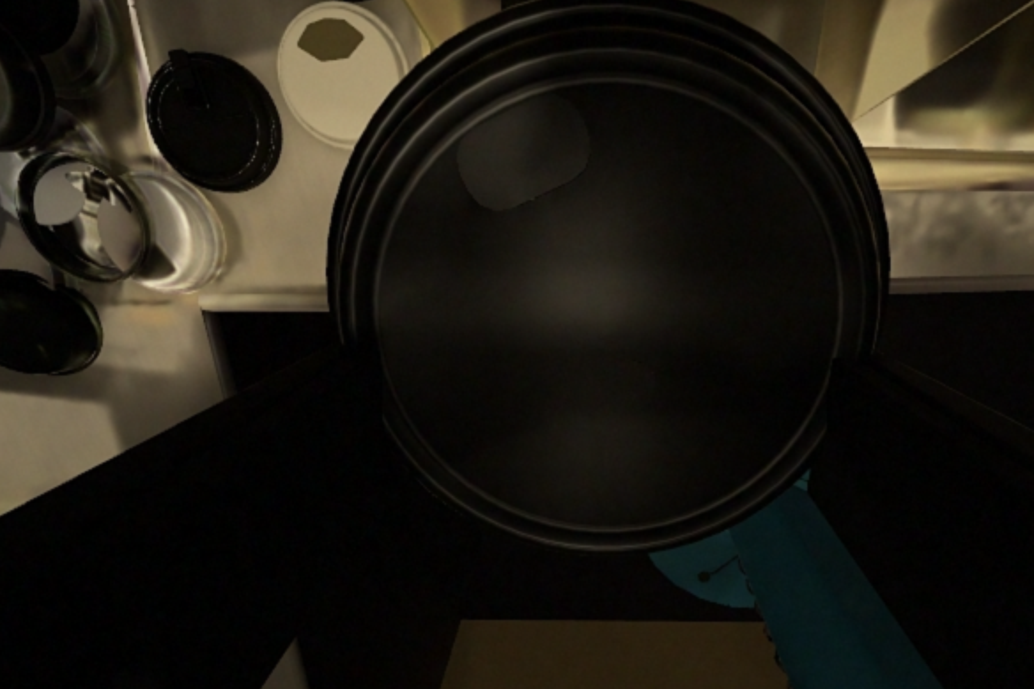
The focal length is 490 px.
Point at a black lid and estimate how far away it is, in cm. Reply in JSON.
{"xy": [700, 245], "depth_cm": 6.3}
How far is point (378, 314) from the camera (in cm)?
6.7
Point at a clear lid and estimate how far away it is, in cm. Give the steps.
Position in the image: (170, 199)
Endpoints: (168, 172), (182, 293)
Apparent size = √((182 − 168)² + (293 − 172)²) = 122 px
Actual size ≈ 8.8 cm
Depth = focal length × actual size ÷ apparent size = 490 × 8.8 ÷ 122 = 35.3 cm
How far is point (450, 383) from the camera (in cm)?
6.9
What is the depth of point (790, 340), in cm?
6.6
